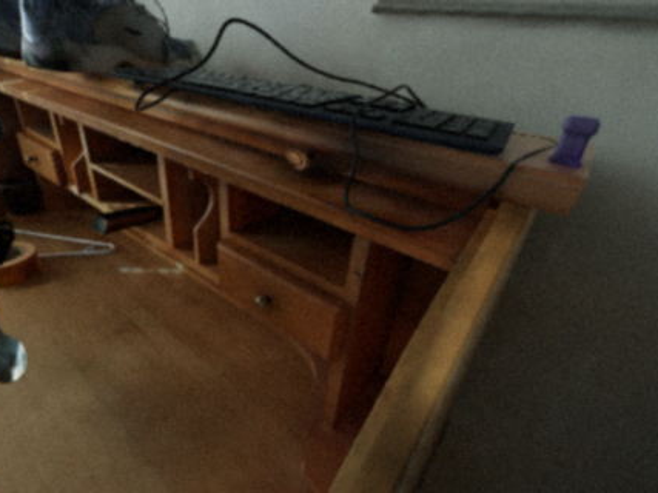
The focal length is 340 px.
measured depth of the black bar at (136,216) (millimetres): 627
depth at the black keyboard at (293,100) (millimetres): 316
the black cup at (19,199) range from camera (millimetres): 884
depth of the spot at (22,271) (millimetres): 688
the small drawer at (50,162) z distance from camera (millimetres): 750
